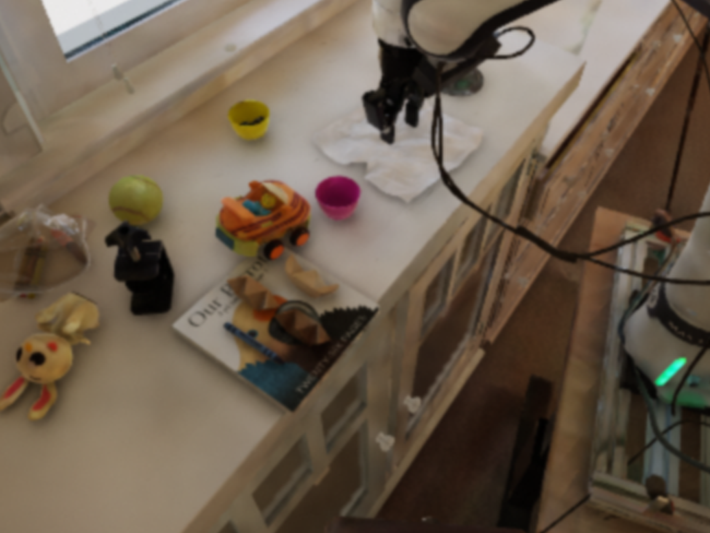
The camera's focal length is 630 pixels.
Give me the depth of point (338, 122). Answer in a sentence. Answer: It's roughly 95.5 cm from the lens.
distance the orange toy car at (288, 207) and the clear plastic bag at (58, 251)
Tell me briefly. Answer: Estimated: 26.3 cm.
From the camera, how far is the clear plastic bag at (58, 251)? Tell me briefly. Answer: Close to 75.6 cm.
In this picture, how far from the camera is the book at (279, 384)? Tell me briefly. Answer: Approximately 70.6 cm.
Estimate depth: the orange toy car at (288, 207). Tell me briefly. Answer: About 78.6 cm from the camera.
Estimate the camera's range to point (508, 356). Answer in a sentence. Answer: The camera is 192.8 cm from point (508, 356).
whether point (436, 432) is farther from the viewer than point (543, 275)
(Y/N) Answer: N
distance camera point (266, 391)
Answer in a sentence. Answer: I'd estimate 70.1 cm.
